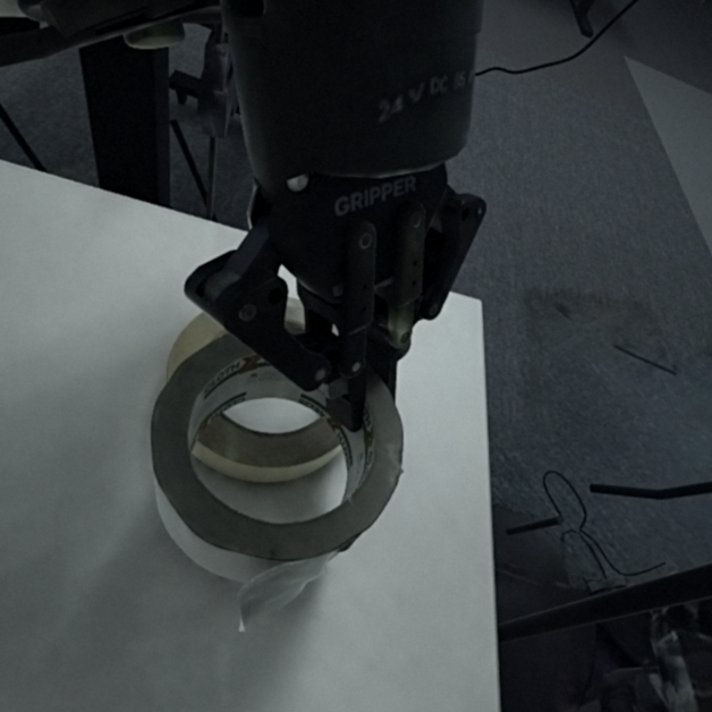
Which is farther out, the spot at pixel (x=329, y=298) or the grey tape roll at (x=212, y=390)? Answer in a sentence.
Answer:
Between the spot at pixel (x=329, y=298) and the grey tape roll at (x=212, y=390), the one lying at greater depth is the grey tape roll at (x=212, y=390).
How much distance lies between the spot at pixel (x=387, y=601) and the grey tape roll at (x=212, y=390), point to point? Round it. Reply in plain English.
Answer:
Straight-line distance, the spot at pixel (x=387, y=601) to the grey tape roll at (x=212, y=390): 6in.
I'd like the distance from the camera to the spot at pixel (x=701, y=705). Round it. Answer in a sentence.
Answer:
The image puts the spot at pixel (x=701, y=705) at a depth of 26in.
